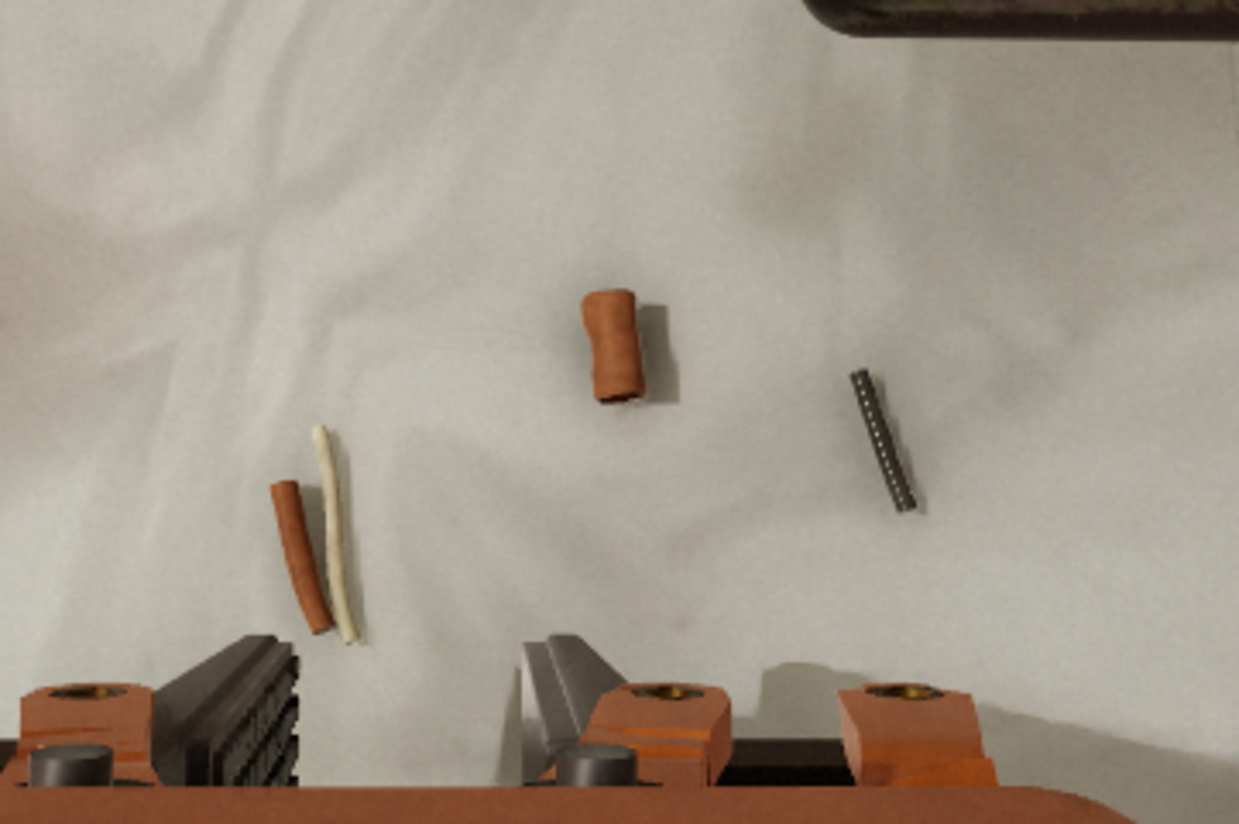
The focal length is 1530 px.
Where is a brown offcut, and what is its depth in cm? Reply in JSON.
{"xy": [290, 496], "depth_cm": 23.6}
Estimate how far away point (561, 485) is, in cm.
24.2
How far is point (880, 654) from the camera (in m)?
0.23
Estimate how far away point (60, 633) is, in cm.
23.4
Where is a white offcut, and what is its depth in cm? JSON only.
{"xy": [338, 516], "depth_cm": 23.7}
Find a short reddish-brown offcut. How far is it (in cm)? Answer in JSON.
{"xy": [616, 365], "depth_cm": 23.9}
